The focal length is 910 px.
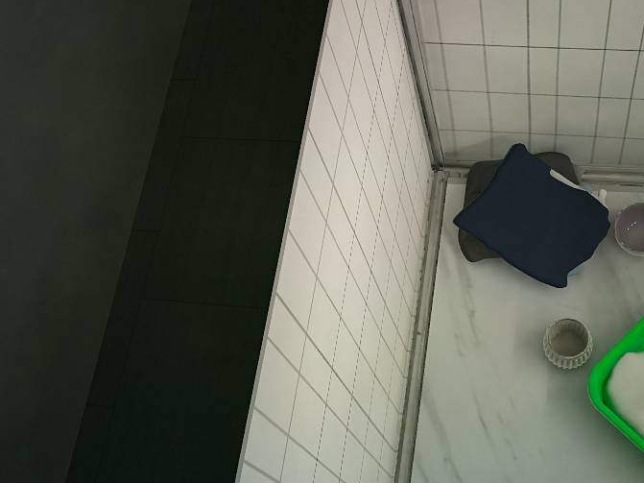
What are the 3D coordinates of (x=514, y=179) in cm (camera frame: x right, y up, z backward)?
(40.8, 13.2, -192.4)

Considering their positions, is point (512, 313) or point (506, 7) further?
point (512, 313)

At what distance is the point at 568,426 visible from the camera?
1.798 m

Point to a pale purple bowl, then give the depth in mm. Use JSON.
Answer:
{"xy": [635, 219], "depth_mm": 1921}

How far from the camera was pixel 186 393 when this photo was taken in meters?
2.827

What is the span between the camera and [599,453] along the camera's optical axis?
5.792 ft

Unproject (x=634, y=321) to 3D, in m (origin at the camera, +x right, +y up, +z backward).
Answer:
(0.637, -0.162, -1.850)

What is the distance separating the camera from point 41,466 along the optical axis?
2668 millimetres

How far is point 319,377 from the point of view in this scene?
1.238 meters

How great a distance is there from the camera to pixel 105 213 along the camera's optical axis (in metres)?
2.926

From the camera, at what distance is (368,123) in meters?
1.424

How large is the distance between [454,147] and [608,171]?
347mm

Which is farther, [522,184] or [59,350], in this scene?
[59,350]

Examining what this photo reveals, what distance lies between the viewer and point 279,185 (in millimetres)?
3044

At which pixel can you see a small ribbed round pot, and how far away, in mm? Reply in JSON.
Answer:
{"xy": [576, 346], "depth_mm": 1852}

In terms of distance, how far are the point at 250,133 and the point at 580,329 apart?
5.294 ft

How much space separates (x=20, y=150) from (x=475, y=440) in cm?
143.7

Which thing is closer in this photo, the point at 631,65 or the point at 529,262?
the point at 631,65

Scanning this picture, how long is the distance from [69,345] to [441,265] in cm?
131.1
